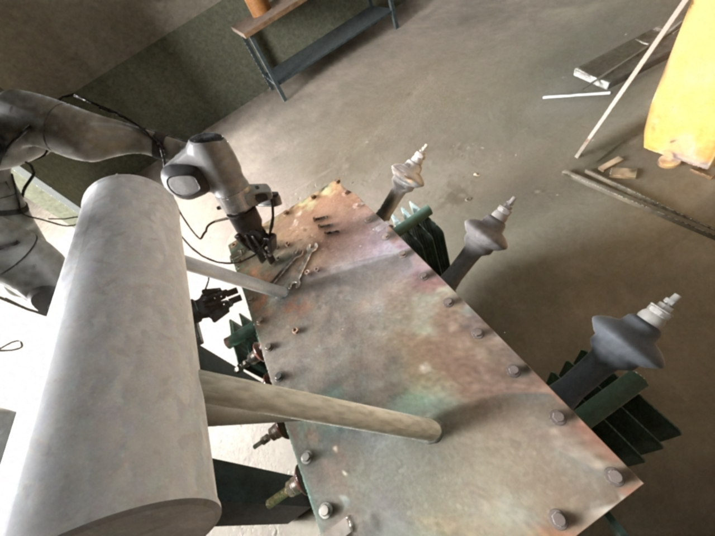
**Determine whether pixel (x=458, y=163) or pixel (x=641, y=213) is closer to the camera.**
pixel (x=641, y=213)

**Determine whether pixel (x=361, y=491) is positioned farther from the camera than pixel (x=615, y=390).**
No

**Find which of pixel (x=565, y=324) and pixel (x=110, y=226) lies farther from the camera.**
pixel (x=565, y=324)

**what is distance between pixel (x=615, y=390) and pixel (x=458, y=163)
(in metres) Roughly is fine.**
2.0

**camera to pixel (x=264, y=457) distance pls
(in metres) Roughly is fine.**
1.7

